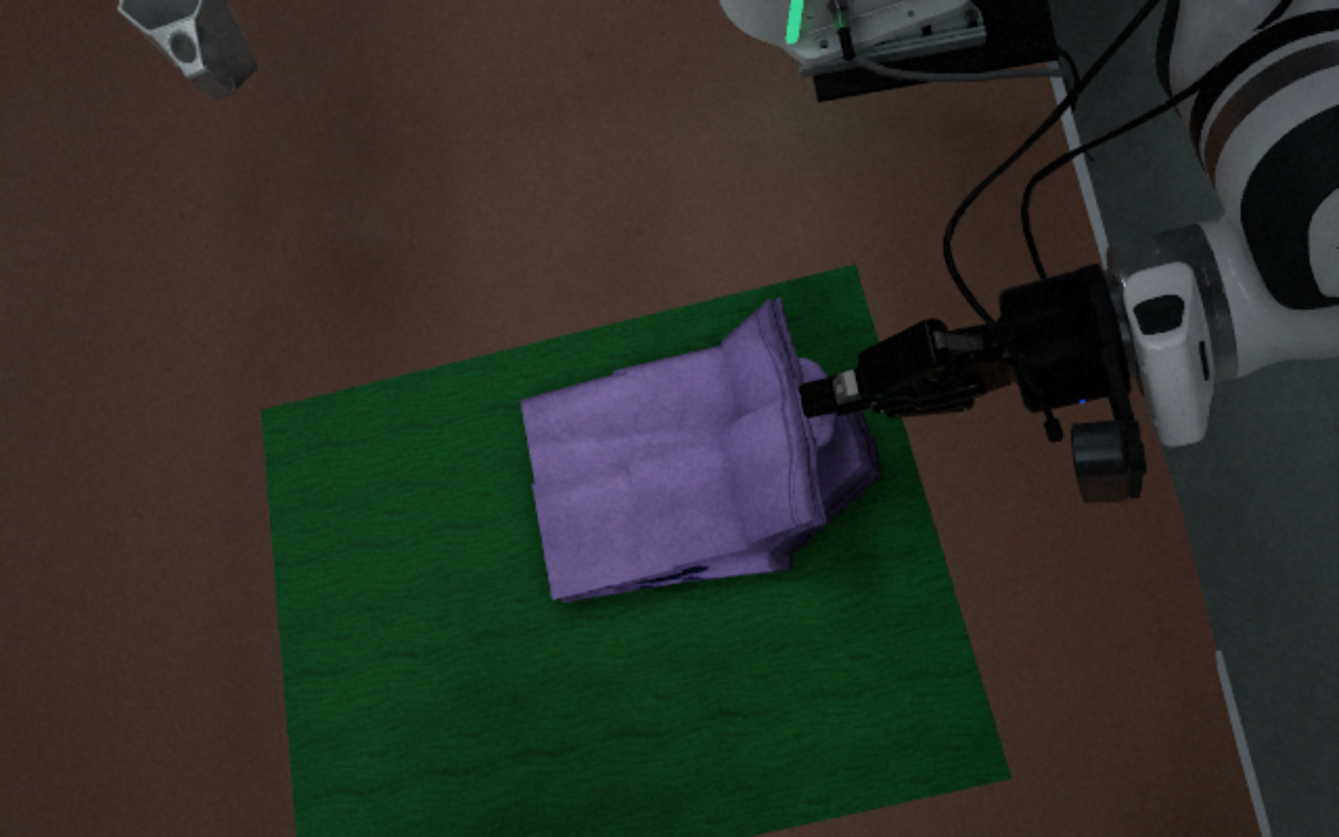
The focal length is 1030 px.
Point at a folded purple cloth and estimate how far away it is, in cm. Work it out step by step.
Location: (605, 448)
Edge pixels: (539, 531), (829, 414)
Size in the image = √((829 - 539)² + (531 - 414)²) = 313 px
Actual size ≈ 21.1 cm
Depth = focal length × actual size / size in the image = 1030 × 21.1 / 313 = 69.4 cm
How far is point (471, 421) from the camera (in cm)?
74.7
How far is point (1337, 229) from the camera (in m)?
0.46
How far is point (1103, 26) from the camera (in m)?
1.75
